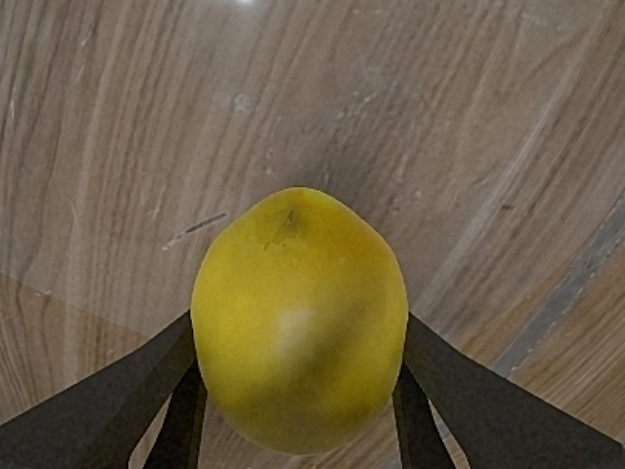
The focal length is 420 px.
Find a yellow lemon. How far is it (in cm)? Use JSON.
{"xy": [282, 355], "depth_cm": 8.0}
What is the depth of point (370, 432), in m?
0.28
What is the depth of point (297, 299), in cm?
8.0
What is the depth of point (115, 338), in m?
0.22
